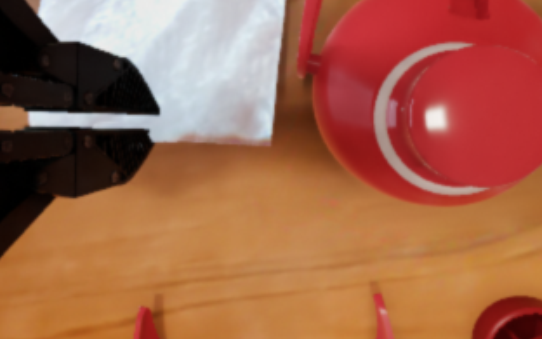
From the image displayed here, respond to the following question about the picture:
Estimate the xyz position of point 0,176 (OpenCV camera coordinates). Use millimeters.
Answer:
(-81, 2, 105)

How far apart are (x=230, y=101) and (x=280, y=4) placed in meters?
0.07

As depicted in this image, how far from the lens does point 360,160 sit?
0.583ft

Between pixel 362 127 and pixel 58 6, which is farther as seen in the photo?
pixel 58 6

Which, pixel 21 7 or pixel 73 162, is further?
pixel 73 162

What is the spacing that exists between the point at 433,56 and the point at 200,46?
4.58 inches

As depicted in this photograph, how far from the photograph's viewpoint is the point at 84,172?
0.425 ft

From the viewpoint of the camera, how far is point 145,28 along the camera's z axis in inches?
7.55

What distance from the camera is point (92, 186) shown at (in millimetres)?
136

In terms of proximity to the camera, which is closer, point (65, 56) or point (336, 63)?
point (65, 56)

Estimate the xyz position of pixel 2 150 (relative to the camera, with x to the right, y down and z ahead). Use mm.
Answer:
(-70, -5, 90)

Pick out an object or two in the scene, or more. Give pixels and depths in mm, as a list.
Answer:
- red rounded container [423, 0]: 165 mm

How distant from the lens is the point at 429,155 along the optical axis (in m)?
0.13

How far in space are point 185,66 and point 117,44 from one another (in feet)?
0.14

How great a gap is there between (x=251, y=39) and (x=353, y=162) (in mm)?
87

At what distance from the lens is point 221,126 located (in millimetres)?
187

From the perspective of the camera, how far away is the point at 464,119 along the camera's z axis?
12.6cm

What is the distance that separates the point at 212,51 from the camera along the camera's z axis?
18.5 centimetres
